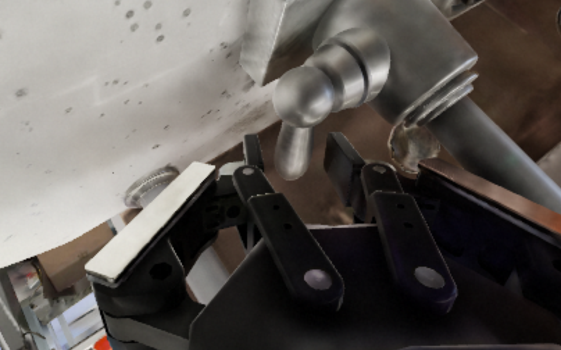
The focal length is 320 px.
[request] What is the distance between the camera and the tap lever at pixel (x=315, y=100) (centimetres)? Round it.
[reply] 12 cm
[request] Going by depth from the camera, is the spot at pixel (x=320, y=157) the nearer one relative to the spot at pixel (x=177, y=299)? Yes or no?
[reply] no
[request] Which object, the spot at pixel (x=270, y=204) or the spot at pixel (x=35, y=225), has more distance to the camera?
[reply] the spot at pixel (x=35, y=225)
[request] What's the z-distance of the spot at pixel (x=132, y=340) from the camera (centimetres)? Round it.
[reply] 8 cm
[request] Please estimate how far the tap lever at pixel (x=315, y=100) lies from the spot at pixel (x=429, y=65). Give it in centimetres. Round it.
[reply] 4 cm
[request] Out of the spot at pixel (x=429, y=65) and the spot at pixel (x=404, y=239), which one is the farther away?
[reply] the spot at pixel (x=429, y=65)
[request] Give me the direct distance from the spot at pixel (x=132, y=340) to the spot at pixel (x=35, y=225). Give it in centimetres. Round it.
[reply] 12 cm
